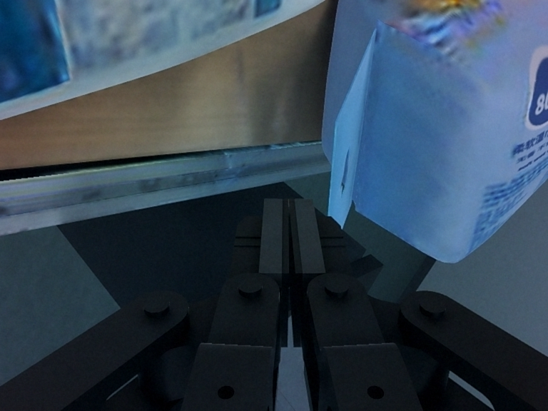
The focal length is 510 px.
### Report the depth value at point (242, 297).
0.102 metres.

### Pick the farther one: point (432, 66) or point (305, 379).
Point (432, 66).

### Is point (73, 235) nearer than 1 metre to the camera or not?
Yes.

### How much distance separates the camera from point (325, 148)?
0.273 metres.

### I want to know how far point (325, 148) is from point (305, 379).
0.176 metres.

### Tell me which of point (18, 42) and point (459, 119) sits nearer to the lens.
Point (18, 42).

